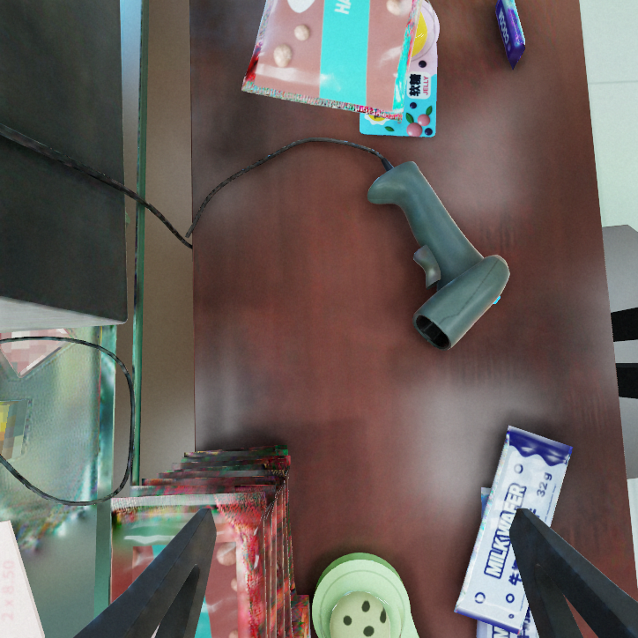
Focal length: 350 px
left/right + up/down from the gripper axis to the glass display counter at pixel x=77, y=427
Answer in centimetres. 17.5 cm left; 4.9 cm down
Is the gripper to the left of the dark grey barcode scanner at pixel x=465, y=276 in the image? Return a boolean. true
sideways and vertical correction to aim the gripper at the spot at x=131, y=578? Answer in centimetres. 12.2 cm left; 9.9 cm down
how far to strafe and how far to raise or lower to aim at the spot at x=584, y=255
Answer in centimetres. 23.1 cm right; 1.6 cm up
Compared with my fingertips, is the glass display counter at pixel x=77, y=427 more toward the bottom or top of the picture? top
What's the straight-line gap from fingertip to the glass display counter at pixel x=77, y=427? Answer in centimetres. about 20.6 cm
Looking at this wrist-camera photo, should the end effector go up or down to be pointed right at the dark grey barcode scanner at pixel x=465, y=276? up
